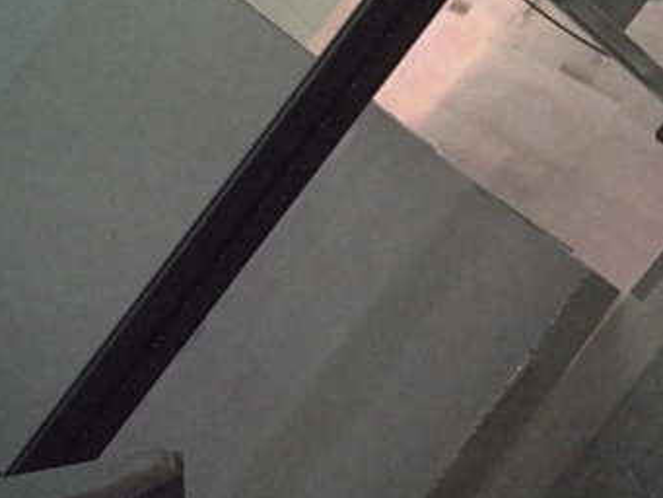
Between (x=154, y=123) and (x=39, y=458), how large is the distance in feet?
2.062

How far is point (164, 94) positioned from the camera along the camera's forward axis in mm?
1603

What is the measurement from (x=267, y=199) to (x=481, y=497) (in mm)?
994

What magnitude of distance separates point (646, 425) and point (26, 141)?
0.925m

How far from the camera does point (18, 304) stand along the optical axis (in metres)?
1.620

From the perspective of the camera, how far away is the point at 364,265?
5.753ft

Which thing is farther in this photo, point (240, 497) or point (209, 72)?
point (240, 497)

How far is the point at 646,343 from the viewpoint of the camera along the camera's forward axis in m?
1.778

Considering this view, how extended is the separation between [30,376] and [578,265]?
0.830 m

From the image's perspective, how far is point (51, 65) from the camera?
155.2 centimetres

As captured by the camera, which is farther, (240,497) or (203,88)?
(240,497)

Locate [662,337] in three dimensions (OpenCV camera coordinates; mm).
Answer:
(491, 132, 1757)

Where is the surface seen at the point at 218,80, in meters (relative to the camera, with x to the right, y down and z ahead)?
(-0.149, -0.224, 1.620)

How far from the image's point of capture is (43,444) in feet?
3.559

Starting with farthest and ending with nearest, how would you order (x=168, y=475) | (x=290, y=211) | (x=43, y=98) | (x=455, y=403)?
(x=455, y=403) → (x=290, y=211) → (x=43, y=98) → (x=168, y=475)

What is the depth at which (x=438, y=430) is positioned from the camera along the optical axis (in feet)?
6.118

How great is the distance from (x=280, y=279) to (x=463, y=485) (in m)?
0.470

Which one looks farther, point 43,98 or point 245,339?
point 245,339

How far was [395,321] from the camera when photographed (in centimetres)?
179.3

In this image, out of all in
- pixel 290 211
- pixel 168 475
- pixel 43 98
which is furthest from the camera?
pixel 290 211

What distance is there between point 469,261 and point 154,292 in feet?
2.709

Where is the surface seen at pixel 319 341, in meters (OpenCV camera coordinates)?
(-0.017, 0.135, 1.764)

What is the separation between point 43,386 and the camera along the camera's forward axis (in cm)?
165.9
